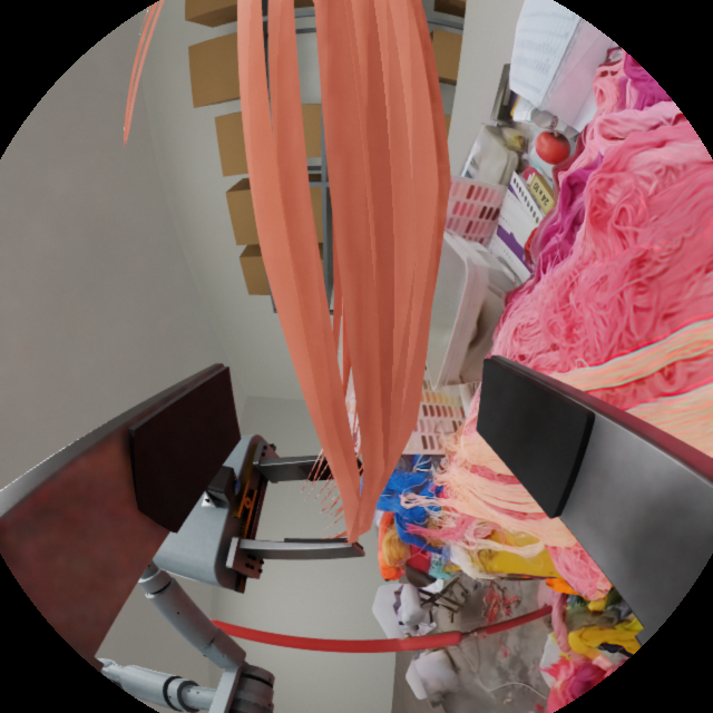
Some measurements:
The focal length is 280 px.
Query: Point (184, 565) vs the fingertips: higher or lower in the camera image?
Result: Point (184, 565) is lower in the camera image.
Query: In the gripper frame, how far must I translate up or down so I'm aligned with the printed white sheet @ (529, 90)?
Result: Around 325 mm up, I think.
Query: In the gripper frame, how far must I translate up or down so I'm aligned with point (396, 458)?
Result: Around 30 mm down, I think.
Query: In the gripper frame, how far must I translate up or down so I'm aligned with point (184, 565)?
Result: Around 159 mm down, I think.
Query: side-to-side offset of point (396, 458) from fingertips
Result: Maybe 16 mm right.
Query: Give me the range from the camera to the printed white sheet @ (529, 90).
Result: I'd say 190 mm.
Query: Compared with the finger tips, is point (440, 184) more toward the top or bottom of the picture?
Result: Point (440, 184) is nearer the top of the picture than the finger tips.
